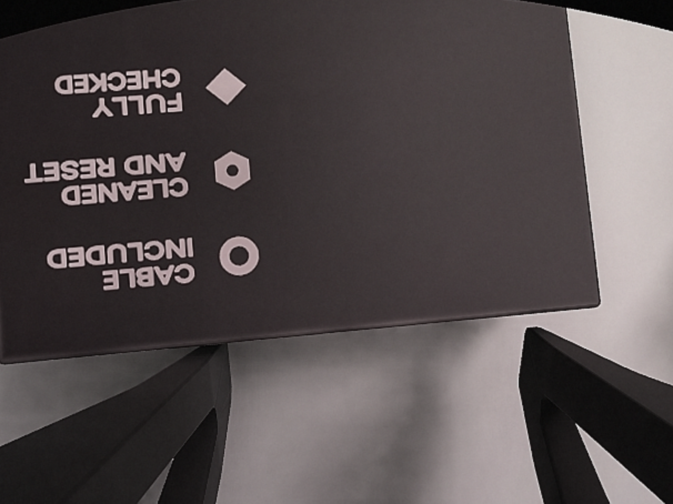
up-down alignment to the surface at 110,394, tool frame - 0.021 m down
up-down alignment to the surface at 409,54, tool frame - 0.058 m up
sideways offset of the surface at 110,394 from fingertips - 0.061 m left
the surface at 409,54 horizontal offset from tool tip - 0.006 m right
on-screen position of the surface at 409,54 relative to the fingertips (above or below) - above
